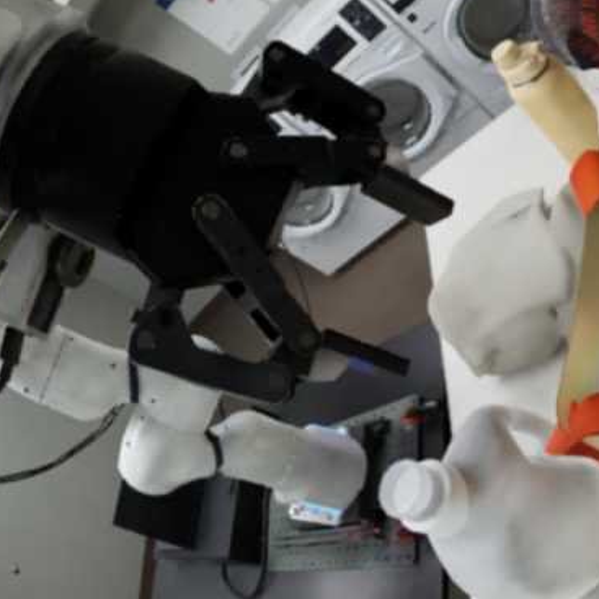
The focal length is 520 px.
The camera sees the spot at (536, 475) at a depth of 37.1 centimeters.
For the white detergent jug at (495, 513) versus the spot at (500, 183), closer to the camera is the white detergent jug at (495, 513).
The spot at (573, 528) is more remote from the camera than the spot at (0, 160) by 22.7 centimeters.
